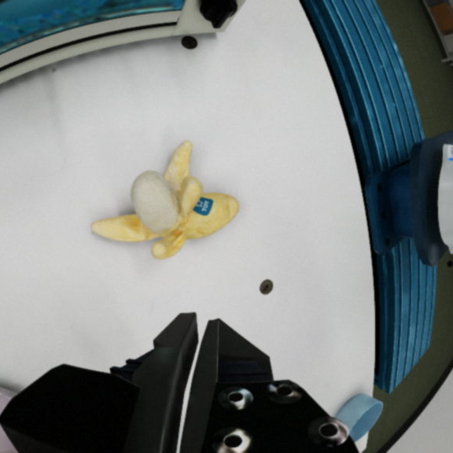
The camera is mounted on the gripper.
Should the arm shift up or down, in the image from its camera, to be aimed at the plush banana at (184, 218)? up
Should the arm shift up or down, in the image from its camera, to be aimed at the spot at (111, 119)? up
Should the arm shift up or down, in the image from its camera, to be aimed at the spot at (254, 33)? up
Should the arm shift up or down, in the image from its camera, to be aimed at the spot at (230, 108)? up
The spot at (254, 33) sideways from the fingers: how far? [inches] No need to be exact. right 2
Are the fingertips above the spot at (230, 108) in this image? no
